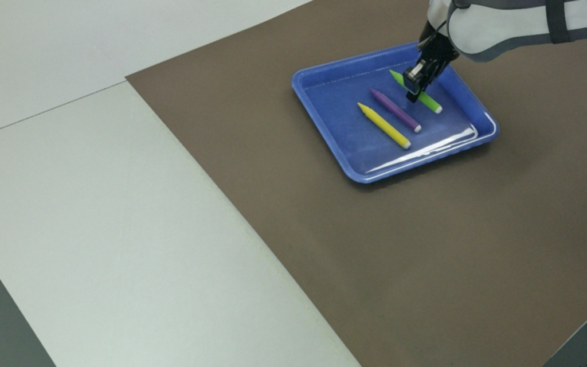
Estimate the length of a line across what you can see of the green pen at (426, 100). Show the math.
Physical span ≈ 5.0 cm
Opposite edges: (419, 94), (440, 111)
Span in pixels = sqrt((440 - 419)^2 + (111 - 94)^2) = 27 px
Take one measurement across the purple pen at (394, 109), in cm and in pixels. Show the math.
Physical span ≈ 12.7 cm
Opposite edges: (369, 88), (419, 130)
Span in pixels = sqrt((419 - 369)^2 + (130 - 88)^2) = 65 px
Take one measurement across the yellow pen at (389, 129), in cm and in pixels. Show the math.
Physical span ≈ 12.8 cm
Opposite edges: (357, 102), (409, 146)
Span in pixels = sqrt((409 - 357)^2 + (146 - 102)^2) = 68 px
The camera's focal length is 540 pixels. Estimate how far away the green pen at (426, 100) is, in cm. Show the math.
Depth = focal length * physical span / span in pixels = 540 * 5.0 / 27 = 100.0 cm
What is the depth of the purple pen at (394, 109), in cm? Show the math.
Depth = focal length * physical span / span in pixels = 540 * 12.7 / 65 = 105.5 cm
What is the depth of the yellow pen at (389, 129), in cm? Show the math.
Depth = focal length * physical span / span in pixels = 540 * 12.8 / 68 = 101.6 cm
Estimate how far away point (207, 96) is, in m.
0.976
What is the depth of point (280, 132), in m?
0.953
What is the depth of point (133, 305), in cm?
74.7
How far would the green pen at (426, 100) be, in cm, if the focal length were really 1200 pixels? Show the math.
Depth = focal length * physical span / span in pixels = 1200 * 5.0 / 27 = 222.2 cm
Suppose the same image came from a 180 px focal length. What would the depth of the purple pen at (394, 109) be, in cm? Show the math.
Depth = focal length * physical span / span in pixels = 180 * 12.7 / 65 = 35.2 cm
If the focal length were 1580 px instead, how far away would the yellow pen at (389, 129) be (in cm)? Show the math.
Depth = focal length * physical span / span in pixels = 1580 * 12.8 / 68 = 297.4 cm
